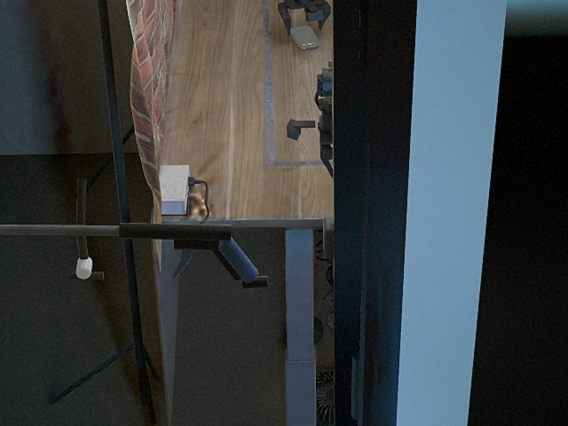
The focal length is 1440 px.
The tin located at (307, 37) is at a depth of 3.97 meters.
From where the picture was taken, point (202, 200) is about 3.45 meters away.
The estimated distance from the white power outlet box located at (177, 192) to the tin located at (307, 37) is 0.79 meters.
The distance between the lens and point (106, 160) is 4.82 meters.
